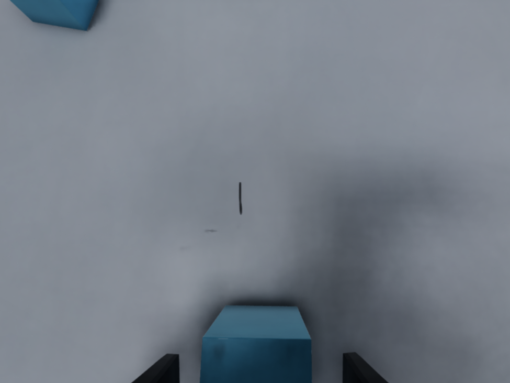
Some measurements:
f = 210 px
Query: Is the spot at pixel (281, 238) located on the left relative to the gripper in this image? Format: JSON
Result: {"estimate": false}
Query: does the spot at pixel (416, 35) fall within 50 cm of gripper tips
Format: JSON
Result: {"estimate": true}
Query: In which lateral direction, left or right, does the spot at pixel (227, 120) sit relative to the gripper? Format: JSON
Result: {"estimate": "left"}
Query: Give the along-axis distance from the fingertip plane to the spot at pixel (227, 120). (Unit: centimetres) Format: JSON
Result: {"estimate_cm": 5.0}
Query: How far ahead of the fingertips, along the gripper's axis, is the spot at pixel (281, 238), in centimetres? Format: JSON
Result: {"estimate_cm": 3.4}
